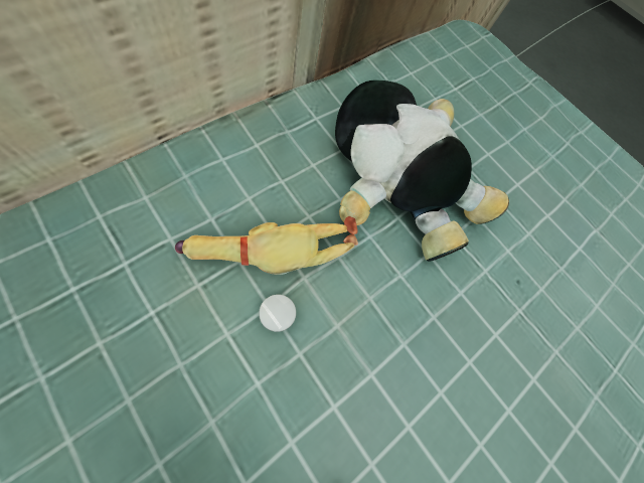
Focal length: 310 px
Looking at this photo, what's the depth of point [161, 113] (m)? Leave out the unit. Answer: 0.291
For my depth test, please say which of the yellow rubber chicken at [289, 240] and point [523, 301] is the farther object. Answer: point [523, 301]
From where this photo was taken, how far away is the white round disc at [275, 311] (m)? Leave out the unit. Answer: 0.244
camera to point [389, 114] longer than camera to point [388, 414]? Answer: Yep
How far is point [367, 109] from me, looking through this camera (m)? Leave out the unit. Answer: 0.283
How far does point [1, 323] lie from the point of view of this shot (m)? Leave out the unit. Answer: 0.219
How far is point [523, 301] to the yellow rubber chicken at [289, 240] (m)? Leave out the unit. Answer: 0.236
